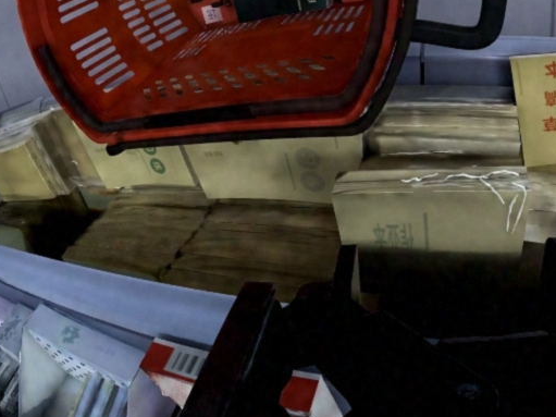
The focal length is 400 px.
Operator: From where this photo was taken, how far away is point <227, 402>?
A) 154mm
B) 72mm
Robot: B
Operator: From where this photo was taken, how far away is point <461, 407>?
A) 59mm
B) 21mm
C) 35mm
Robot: A
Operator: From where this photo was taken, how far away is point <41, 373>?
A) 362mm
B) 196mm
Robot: A
